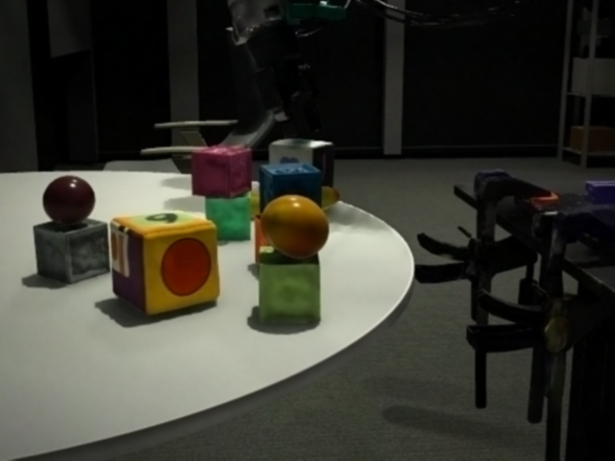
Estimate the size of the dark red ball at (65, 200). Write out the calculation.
Real span ≈ 5.1 cm
Edge pixels: (43, 200), (95, 200)
Apparent span = 95 - 43 = 52 px
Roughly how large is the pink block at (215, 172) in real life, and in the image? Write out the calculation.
Real span ≈ 7.4 cm
Edge pixels: (191, 172), (251, 172)
Apparent span = 251 - 191 = 60 px
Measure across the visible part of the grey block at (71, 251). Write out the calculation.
Real span ≈ 7.4 cm
Edge pixels: (35, 254), (108, 249)
Apparent span = √((108 - 35)² + (254 - 249)²) = 73 px
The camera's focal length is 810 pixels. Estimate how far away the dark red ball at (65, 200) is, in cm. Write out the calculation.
Depth = focal length × real span / apparent span = 810 × 5.1 / 52 = 79.4 cm
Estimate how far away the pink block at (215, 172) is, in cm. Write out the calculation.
Depth = focal length × real span / apparent span = 810 × 7.4 / 60 = 99.9 cm
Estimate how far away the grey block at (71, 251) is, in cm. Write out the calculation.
Depth = focal length × real span / apparent span = 810 × 7.4 / 73 = 82.1 cm
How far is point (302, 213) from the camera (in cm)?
69.6
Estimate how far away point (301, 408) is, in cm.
215.1
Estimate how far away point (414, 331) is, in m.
2.70
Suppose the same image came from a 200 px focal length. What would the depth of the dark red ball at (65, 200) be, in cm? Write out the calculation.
Depth = focal length × real span / apparent span = 200 × 5.1 / 52 = 19.6 cm
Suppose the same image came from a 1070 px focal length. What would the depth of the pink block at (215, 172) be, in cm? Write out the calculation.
Depth = focal length × real span / apparent span = 1070 × 7.4 / 60 = 132.0 cm
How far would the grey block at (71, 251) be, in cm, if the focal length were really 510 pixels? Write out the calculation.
Depth = focal length × real span / apparent span = 510 × 7.4 / 73 = 51.7 cm
